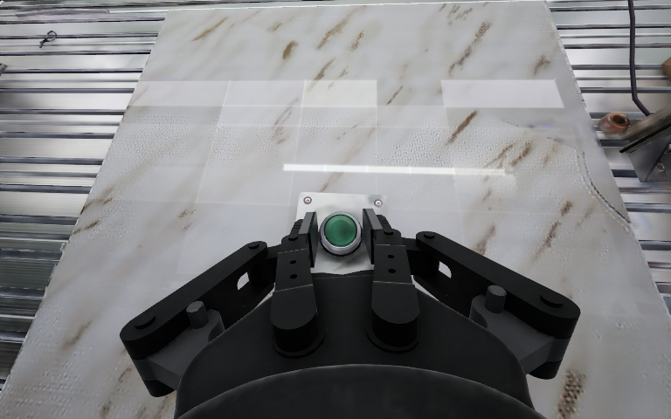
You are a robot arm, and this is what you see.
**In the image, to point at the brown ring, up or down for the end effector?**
Up.

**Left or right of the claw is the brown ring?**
Right.

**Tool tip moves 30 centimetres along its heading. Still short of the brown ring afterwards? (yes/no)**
No.

